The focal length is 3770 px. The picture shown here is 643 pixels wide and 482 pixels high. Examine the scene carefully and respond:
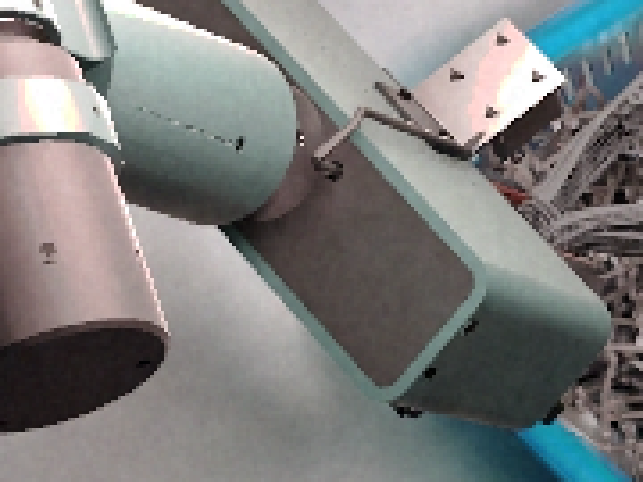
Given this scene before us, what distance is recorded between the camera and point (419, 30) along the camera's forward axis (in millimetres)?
1298

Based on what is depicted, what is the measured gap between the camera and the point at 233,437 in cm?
118.8

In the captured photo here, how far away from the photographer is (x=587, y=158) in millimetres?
1113

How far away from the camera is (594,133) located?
111.0 centimetres

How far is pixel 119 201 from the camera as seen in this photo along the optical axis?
2.749ft

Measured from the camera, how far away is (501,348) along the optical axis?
959mm

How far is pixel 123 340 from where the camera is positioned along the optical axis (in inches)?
32.33

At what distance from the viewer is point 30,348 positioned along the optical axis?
0.808 m
